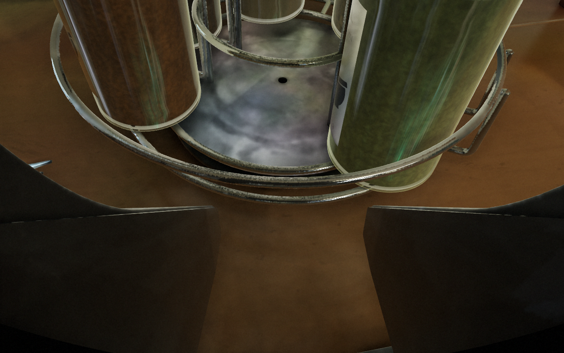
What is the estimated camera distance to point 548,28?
26.2cm

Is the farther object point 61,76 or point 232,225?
point 232,225

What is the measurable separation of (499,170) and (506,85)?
6.5 cm

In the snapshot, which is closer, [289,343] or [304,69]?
[289,343]

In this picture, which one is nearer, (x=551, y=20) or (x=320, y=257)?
(x=320, y=257)

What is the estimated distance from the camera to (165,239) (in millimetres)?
71

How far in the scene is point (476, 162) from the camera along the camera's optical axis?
0.623 feet

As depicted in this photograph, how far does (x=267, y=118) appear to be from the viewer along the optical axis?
0.18 m

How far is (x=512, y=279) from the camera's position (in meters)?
0.05

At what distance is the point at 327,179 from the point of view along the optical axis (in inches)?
4.61

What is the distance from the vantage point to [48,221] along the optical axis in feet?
0.12

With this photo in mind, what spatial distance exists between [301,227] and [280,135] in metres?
0.04

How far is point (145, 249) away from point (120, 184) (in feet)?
0.41

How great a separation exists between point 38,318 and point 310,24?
0.22 metres

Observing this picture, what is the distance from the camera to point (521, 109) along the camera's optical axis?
214 mm

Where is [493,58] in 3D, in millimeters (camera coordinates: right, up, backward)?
(123, 68, -240)

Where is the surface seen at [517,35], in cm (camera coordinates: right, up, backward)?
(14.6, 8.8, -25.6)

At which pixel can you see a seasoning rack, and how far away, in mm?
(272, 84), 198 mm
